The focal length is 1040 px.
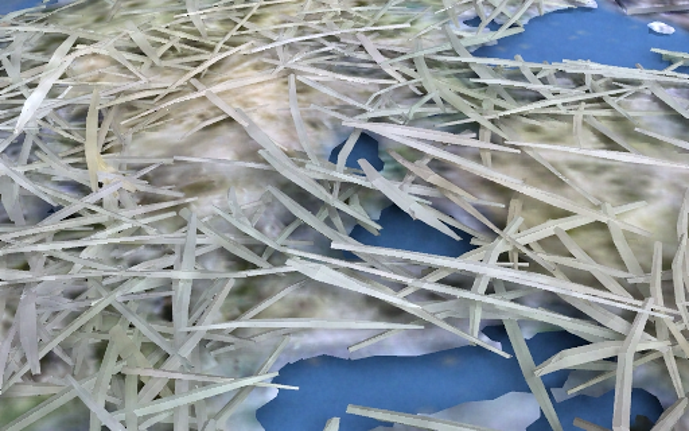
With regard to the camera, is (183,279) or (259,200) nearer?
(183,279)

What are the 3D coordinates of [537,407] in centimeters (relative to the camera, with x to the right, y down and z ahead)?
(3.6, 3.6, 19.5)

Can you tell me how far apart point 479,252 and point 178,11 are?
6.86 inches

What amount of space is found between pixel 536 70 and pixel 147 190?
12.4 cm

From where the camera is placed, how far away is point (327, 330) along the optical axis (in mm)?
215

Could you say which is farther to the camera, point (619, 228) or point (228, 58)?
point (228, 58)

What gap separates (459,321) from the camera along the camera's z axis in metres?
0.216

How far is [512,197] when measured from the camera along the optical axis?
0.831 ft

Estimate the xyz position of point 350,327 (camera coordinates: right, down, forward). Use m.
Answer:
(0.001, 0.023, 0.208)

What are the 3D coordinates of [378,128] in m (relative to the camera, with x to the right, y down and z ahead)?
(0.009, -0.022, 0.265)

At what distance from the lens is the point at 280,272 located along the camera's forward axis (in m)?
0.229

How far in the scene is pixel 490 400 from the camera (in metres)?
0.197

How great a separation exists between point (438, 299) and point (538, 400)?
0.115 feet

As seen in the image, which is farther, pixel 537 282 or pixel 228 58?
pixel 228 58

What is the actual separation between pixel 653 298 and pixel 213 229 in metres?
0.099

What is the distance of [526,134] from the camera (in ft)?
0.916

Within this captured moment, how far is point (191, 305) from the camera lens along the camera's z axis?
8.84 inches

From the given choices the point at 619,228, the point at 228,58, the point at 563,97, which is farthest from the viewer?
the point at 228,58

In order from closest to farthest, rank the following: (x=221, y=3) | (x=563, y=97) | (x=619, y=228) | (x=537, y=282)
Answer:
1. (x=537, y=282)
2. (x=619, y=228)
3. (x=563, y=97)
4. (x=221, y=3)

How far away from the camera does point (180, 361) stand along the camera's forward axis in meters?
0.204

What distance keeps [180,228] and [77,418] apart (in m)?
0.060

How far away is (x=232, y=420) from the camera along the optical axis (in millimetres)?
196

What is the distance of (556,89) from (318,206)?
0.278ft
